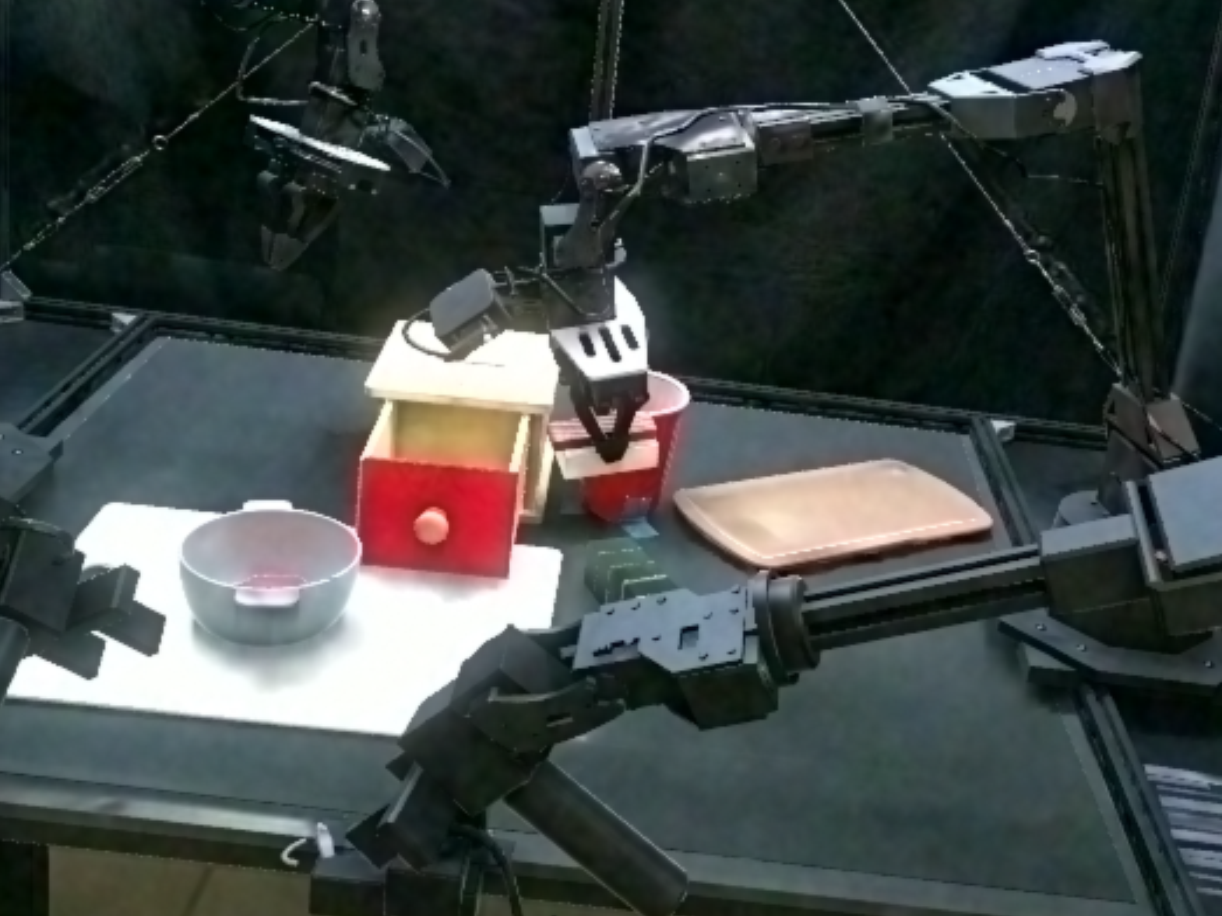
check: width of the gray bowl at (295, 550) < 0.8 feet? yes
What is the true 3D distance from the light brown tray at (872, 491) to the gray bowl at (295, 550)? 1.8 feet
